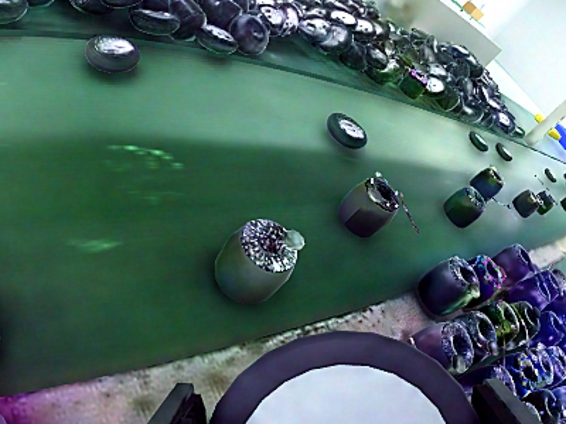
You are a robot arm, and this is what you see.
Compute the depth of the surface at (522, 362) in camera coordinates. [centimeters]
33.4cm.

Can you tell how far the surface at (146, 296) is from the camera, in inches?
10.0in.

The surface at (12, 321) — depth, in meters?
0.195m.

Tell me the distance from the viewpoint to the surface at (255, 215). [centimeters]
35.2cm.

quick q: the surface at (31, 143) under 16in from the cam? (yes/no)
Yes.

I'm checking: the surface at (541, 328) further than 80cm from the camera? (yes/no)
No.

